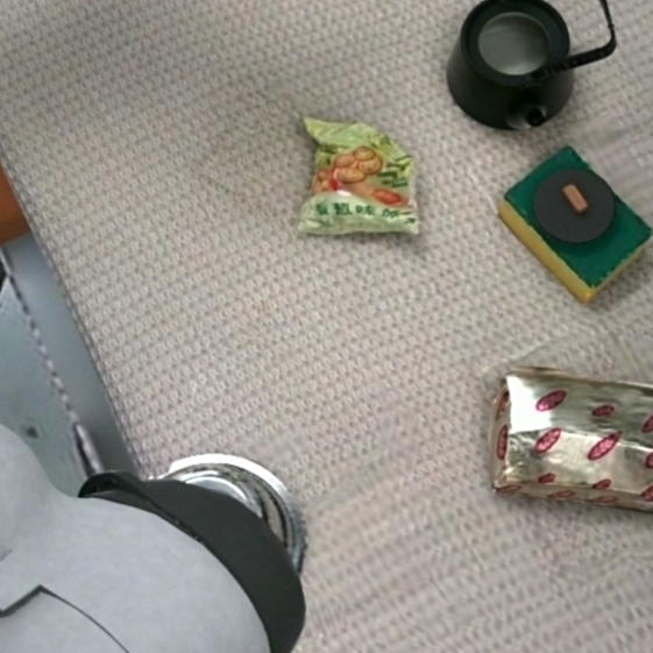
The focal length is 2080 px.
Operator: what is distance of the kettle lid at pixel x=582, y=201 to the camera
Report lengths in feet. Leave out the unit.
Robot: 4.8
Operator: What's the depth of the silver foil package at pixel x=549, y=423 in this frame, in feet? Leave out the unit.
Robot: 4.6
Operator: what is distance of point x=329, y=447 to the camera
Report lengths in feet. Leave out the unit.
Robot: 4.7
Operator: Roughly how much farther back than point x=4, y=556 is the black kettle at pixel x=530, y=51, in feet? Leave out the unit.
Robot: 2.2
